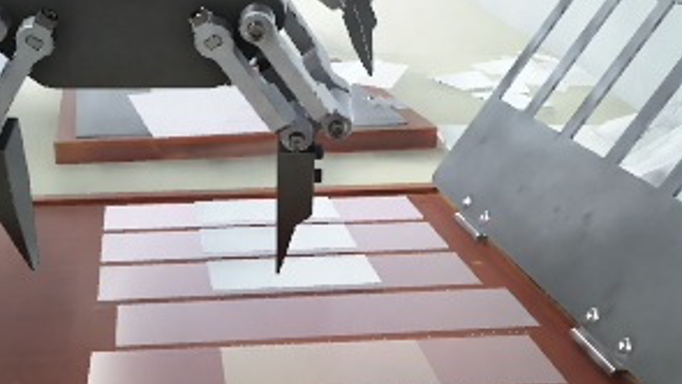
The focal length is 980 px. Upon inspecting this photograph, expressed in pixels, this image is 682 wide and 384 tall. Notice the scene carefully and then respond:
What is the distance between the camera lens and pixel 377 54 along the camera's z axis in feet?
3.724

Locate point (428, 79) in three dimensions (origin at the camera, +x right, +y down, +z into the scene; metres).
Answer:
(0.086, -0.111, 0.992)

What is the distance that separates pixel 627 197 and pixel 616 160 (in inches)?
1.03

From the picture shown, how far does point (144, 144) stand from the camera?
677 mm

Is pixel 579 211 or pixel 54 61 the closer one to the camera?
pixel 54 61

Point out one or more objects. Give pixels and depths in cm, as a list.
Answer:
- white strip (306, 271): 45.2 cm
- translucent plastic film (264, 368): 36.3 cm

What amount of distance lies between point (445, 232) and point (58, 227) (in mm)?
203

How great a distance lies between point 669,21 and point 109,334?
22.88 inches

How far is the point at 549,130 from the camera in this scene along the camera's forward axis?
1.631 feet

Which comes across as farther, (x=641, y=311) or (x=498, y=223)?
(x=498, y=223)

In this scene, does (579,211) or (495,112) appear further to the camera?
(495,112)

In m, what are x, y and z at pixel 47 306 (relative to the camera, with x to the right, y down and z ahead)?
(-0.126, 0.049, 0.412)

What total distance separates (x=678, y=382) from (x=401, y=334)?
0.108 meters

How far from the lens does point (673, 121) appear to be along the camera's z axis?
31.31 inches

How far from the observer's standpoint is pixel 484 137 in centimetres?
55.1

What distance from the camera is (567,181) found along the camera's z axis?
459 mm

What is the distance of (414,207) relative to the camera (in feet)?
1.835

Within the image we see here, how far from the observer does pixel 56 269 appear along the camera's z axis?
0.452 metres
